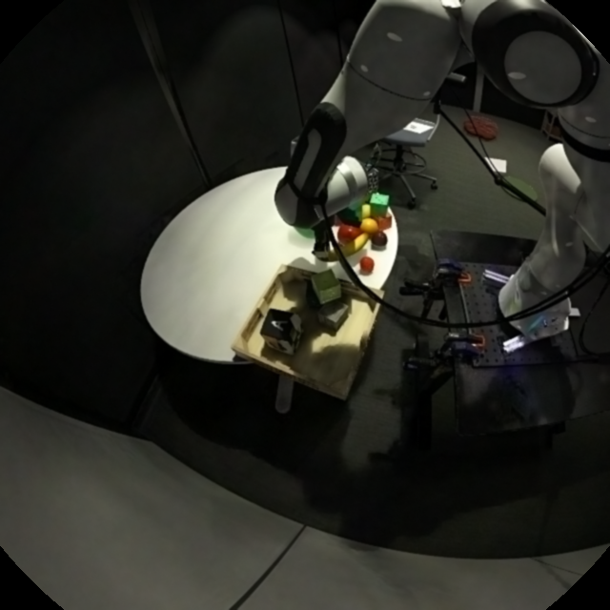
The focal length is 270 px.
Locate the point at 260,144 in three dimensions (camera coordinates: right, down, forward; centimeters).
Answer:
(-34.1, -123.7, 178.9)

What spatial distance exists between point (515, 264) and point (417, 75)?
2.314 feet

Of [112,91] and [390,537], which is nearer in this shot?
[112,91]

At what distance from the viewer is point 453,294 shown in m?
0.618

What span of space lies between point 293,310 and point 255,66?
1902mm

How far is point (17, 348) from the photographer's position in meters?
0.622

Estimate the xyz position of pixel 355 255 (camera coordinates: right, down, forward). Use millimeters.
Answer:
(157, -151, 805)

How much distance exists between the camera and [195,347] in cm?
71.4

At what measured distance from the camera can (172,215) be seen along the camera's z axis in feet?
4.266

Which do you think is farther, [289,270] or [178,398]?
[178,398]

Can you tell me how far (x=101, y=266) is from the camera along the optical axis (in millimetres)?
976

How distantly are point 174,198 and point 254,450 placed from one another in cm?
139.8

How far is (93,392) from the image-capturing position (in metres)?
1.033

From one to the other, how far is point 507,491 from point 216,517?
1.336 metres

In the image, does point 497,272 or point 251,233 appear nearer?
point 497,272

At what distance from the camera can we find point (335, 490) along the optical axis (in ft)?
3.404

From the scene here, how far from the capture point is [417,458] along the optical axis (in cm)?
104.8
